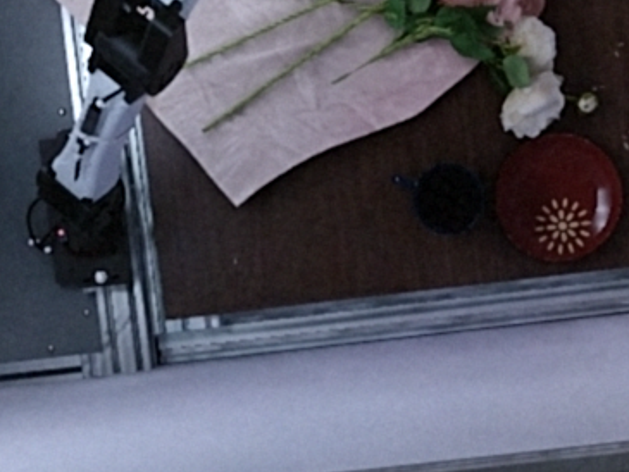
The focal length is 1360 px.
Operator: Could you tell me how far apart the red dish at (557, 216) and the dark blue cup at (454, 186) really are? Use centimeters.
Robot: 13
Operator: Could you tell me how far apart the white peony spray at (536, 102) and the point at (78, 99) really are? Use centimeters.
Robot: 58
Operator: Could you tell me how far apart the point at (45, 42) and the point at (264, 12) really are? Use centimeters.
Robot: 28
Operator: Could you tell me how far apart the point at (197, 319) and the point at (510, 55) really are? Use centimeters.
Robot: 52
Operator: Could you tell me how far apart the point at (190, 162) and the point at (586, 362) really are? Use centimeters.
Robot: 66
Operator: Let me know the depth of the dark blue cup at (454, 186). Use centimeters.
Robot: 169
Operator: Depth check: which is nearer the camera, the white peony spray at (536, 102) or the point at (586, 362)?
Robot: point at (586, 362)
